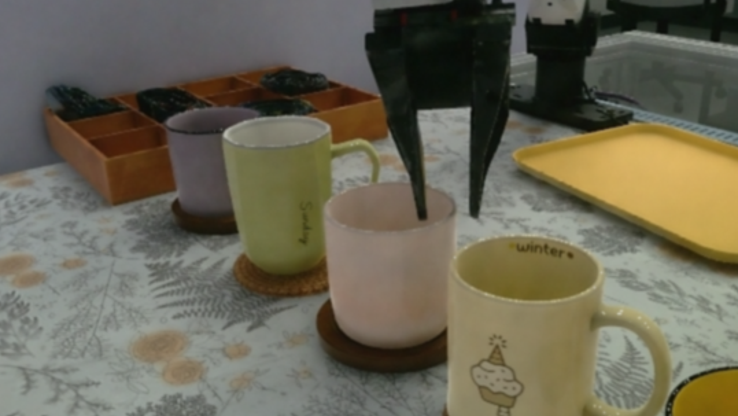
Please determine whether the brown coaster seen at x=206, y=225 is closer to the camera than the cream cup seen at x=509, y=389.
No.
Distance of the light green cup seen at x=281, y=217 from the lens (cm)? Digits only.
58.3
Please compare the point at x=121, y=80 and the yellow tray seen at x=731, y=183 and say which is nearer to the camera.
yellow tray seen at x=731, y=183
ok so the point at x=384, y=85 and the point at x=665, y=154, which one is further away from the camera in this shot
point at x=665, y=154
